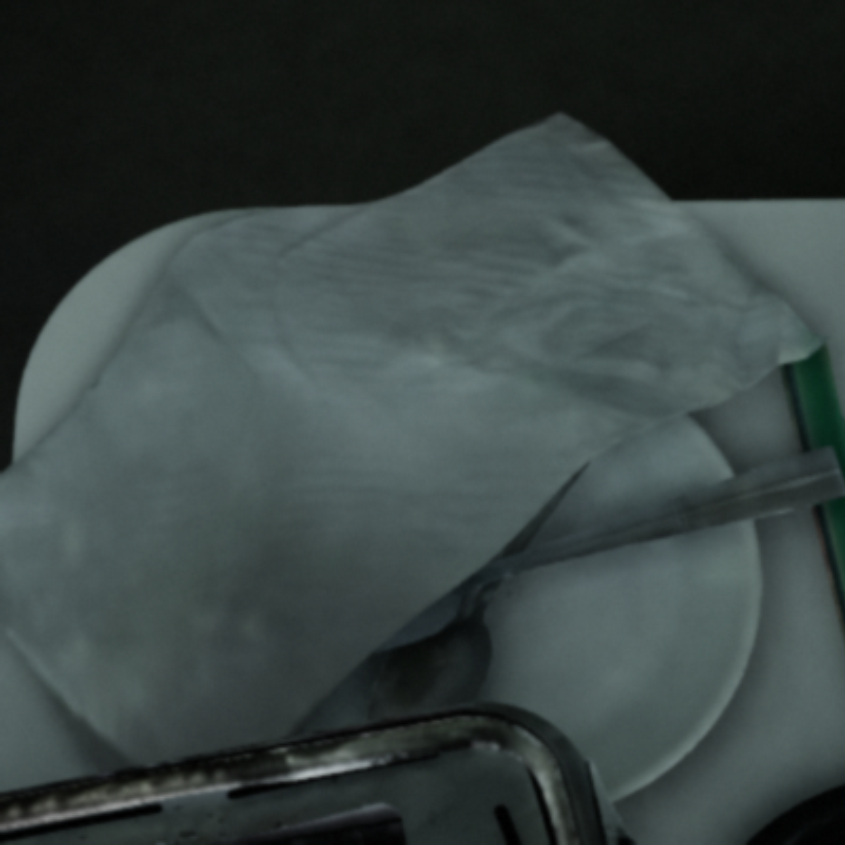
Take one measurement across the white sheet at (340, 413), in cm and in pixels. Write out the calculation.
Real size ~ 27.5 cm
Edges: (18, 650), (655, 183)
Size in the image = sqrt((655 - 18)**2 + (650 - 183)**2) = 790 px
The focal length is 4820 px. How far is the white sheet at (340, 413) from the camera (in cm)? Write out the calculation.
Distance = focal length * real size / size in the image = 4820 * 27.5 / 790 = 167.8 cm
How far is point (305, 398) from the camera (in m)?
1.633
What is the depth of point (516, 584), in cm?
162.7
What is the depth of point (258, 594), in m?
1.600
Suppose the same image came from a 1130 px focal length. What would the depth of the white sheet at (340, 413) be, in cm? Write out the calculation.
Distance = focal length * real size / size in the image = 1130 * 27.5 / 790 = 39.3 cm
